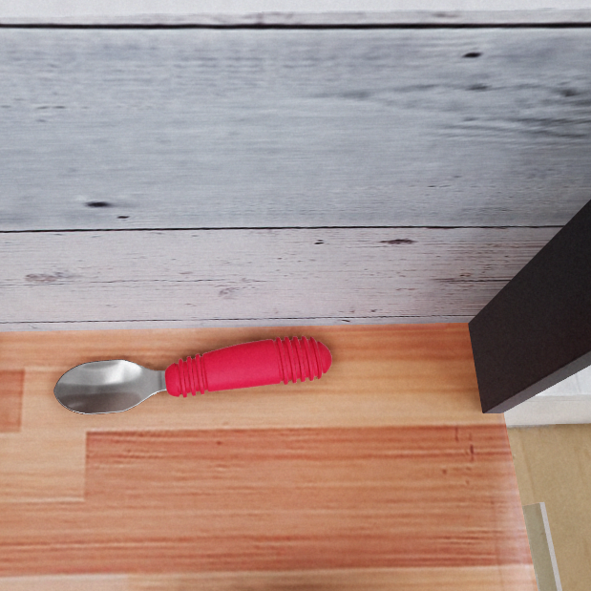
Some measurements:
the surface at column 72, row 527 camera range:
33.3 centimeters
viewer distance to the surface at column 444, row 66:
17.7 centimeters
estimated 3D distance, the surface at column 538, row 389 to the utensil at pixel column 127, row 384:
19.3 centimeters
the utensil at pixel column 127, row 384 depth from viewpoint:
35.5 centimeters
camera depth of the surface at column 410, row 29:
16.3 centimeters
